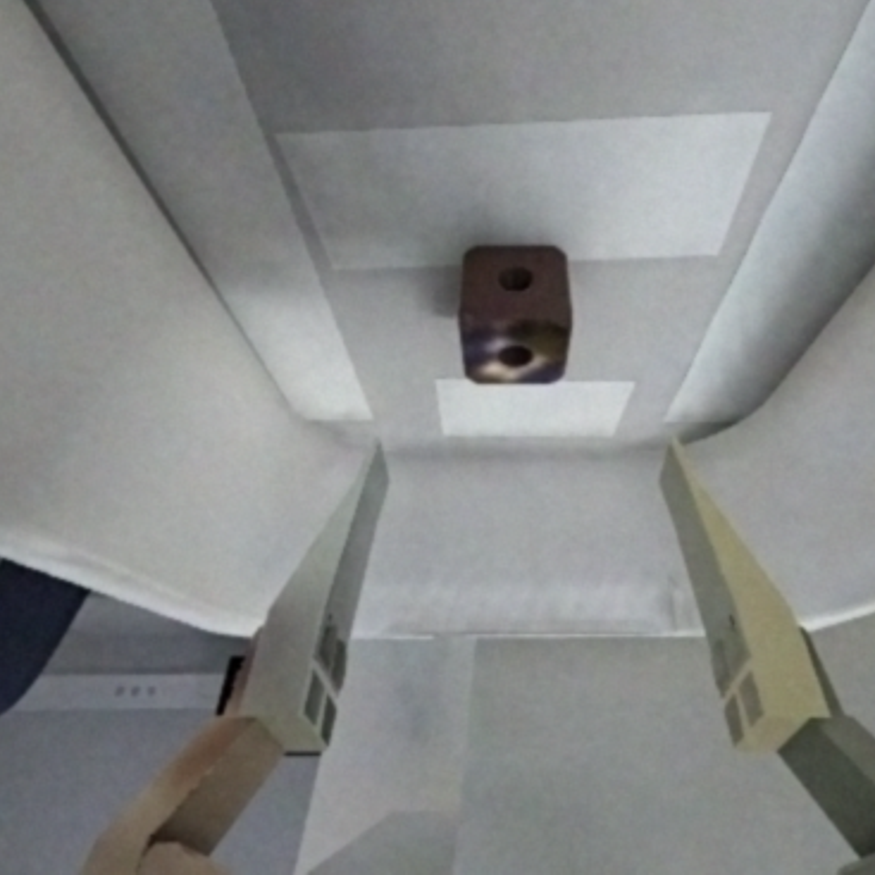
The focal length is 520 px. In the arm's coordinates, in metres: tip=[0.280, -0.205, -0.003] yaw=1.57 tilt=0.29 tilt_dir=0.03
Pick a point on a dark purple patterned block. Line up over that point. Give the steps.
Dark purple patterned block: at (518, 306)
Going straight down, the gripper lands at: (521, 334)
Gap right in the picture: about -0.001 m
Gap up in the picture: about 0.018 m
Picture right, in the arm's axes = (cos(yaw), sin(yaw)) = (cos(1.57), sin(1.57)) = (0.001, 1.000)
Picture up, in the arm's axes = (-sin(yaw), cos(yaw)) = (-1.000, 0.001)
Move = gap right * picture right + gap up * picture up = -0.001 * (0.001, 1.000) + 0.018 * (-1.000, 0.001) = (-0.018, -0.001) m
Goal = tip + move = (0.280, -0.205) + (-0.018, -0.001) = (0.262, -0.206) m
Distance to move = sqrt((-0.018)^2 + (-0.001)^2) = 0.018 m
Lined up to begin with (within 0.02 m)? 0.018 < 0.02, so yes
